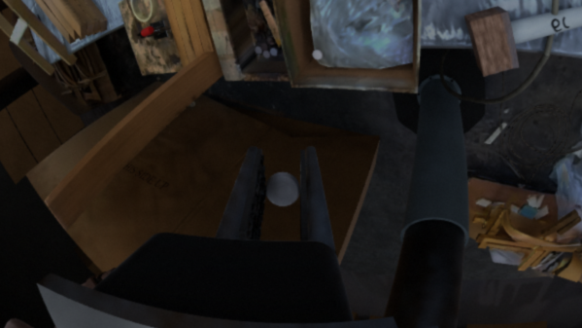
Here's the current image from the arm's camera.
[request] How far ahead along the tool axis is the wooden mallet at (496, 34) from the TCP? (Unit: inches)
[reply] 9.1 inches from the fingertips.
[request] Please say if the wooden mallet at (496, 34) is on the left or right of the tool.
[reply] Right, that's it.
